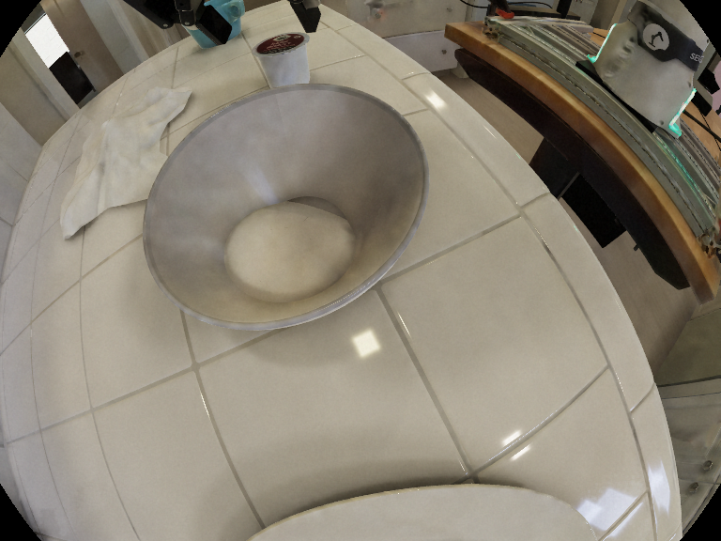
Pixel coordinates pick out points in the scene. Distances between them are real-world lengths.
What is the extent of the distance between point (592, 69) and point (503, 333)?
0.432m

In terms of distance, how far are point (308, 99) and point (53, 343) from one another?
0.287 m

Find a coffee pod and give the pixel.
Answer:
(288,62)

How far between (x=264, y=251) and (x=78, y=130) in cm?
49.7

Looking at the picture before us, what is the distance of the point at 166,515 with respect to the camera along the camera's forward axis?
0.101 metres

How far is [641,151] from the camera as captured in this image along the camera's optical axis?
22.8 centimetres

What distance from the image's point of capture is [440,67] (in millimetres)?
1501

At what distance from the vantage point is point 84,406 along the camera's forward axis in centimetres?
12.5

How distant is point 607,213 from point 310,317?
0.789 metres

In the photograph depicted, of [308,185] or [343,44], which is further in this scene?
[343,44]

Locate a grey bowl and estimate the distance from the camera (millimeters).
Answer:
[360,158], 145 millimeters

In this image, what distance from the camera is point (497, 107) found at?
1516 millimetres

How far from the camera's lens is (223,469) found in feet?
0.379

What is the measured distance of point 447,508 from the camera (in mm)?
87

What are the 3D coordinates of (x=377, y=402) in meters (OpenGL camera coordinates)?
(0.008, -0.063, -0.127)

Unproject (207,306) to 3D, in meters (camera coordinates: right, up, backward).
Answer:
(-0.058, -0.014, -0.098)

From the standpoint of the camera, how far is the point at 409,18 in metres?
1.113

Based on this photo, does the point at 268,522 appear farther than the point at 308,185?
No

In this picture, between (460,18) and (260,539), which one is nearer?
(260,539)

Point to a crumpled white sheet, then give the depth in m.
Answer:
(112, 148), 0.198 m
